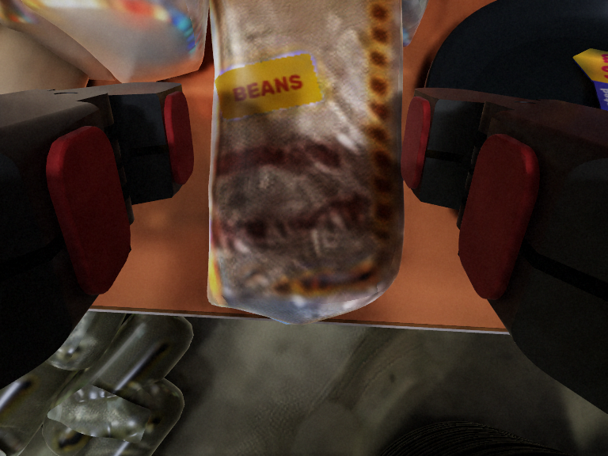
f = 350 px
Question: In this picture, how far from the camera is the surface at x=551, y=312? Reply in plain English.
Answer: That's 6.3 centimeters.

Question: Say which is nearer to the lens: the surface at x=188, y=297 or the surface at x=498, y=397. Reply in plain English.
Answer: That would be the surface at x=188, y=297.

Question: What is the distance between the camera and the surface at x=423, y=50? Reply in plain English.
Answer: Roughly 28.5 centimeters from the viewpoint.

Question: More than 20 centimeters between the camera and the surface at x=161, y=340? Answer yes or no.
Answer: Yes.

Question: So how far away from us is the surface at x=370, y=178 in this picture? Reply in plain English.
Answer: 17.0 centimeters from the camera.

